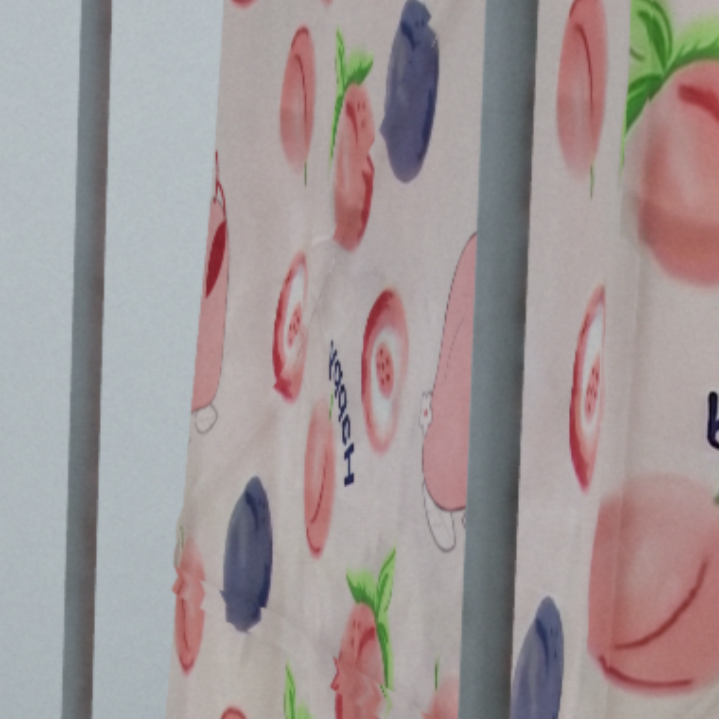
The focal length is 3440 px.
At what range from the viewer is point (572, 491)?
1.77 meters

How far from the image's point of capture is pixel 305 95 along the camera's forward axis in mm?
2340

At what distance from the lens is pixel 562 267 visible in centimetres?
182.5

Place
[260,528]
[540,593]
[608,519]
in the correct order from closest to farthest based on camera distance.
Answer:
[608,519]
[540,593]
[260,528]

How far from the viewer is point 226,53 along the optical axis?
8.211ft

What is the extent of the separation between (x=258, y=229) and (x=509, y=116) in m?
0.90

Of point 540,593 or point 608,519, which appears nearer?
point 608,519

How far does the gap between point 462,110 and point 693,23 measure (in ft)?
1.16

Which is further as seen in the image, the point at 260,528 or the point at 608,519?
the point at 260,528

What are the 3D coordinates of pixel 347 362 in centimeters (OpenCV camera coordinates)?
(-0.8, 0.2, 217.2)

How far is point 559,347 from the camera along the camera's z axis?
1822mm

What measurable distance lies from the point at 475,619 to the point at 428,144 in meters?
0.53

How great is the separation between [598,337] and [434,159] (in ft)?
1.02

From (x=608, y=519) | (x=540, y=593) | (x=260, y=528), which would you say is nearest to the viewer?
(x=608, y=519)

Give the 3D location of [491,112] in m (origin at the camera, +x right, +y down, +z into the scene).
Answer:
(0.059, -0.111, 1.544)

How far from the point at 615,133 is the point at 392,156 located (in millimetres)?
396

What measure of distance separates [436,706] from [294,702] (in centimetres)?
33.5

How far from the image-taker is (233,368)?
2.45m

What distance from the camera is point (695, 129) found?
5.368 feet

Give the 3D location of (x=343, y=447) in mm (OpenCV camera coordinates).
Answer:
(-10, 56, 2170)

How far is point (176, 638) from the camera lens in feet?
8.36

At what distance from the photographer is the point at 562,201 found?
6.002 ft
